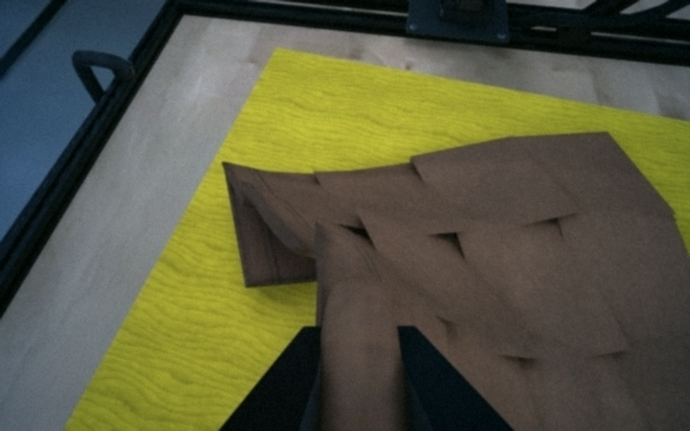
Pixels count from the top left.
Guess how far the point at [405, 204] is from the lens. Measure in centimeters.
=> 25.9 cm
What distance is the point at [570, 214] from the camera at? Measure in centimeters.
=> 25.7 cm
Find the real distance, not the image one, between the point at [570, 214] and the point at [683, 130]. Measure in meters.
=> 0.171 m
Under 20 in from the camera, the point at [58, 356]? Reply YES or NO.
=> YES
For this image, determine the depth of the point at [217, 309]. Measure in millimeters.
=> 259 mm
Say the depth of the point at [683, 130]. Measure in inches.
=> 13.4 in
